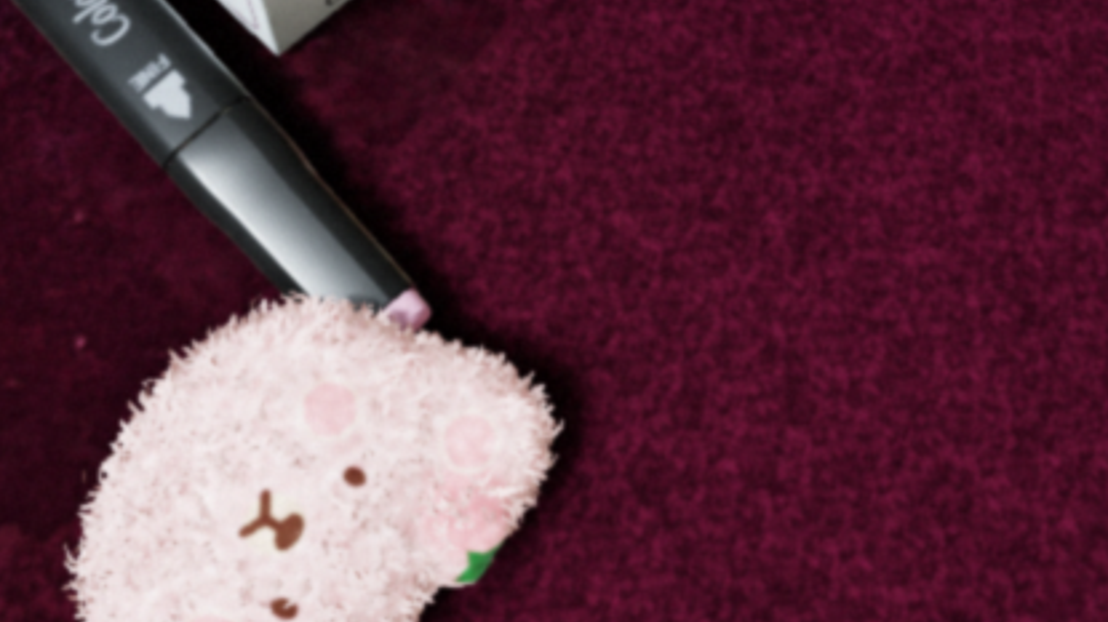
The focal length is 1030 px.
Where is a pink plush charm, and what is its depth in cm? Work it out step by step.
Position in the image: (300, 537)
Opposite edges: (98, 471), (541, 471)
Span in the image = 541 - 98 = 443 px
True span ≈ 5.0 cm
Depth = focal length × true span / span in the image = 1030 × 5.0 / 443 = 11.6 cm
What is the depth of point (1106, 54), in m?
0.170
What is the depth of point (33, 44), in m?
0.156
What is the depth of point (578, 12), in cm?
16.6
